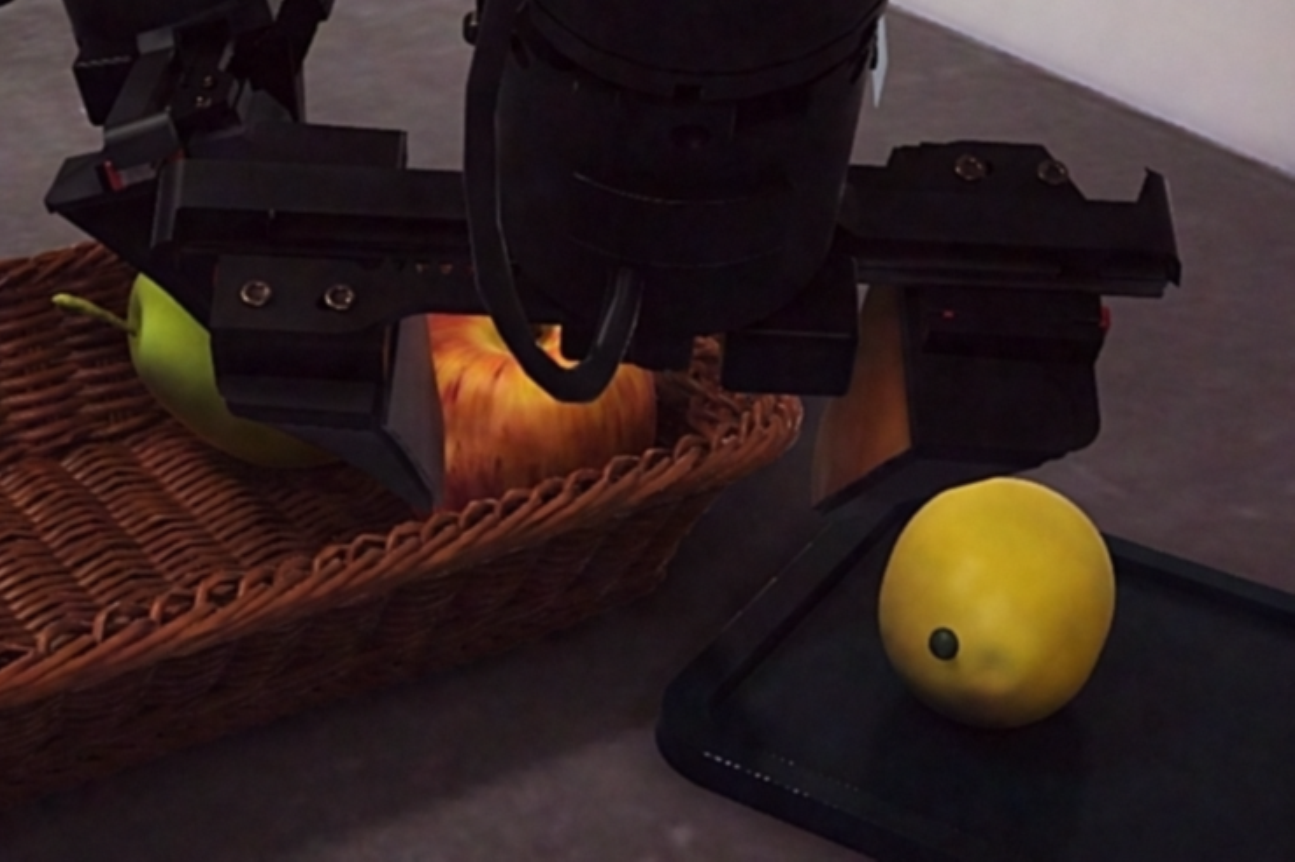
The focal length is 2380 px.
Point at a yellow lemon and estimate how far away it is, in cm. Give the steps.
Position in the image: (1010, 582)
Edge pixels: (957, 721), (1036, 483)
Apparent size = √((1036 − 957)² + (721 − 483)²) = 251 px
True size ≈ 6.4 cm
Depth = focal length × true size / apparent size = 2380 × 6.4 / 251 = 60.7 cm
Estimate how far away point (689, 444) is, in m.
0.616
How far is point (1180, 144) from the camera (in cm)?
98.7
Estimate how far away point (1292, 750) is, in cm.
59.7
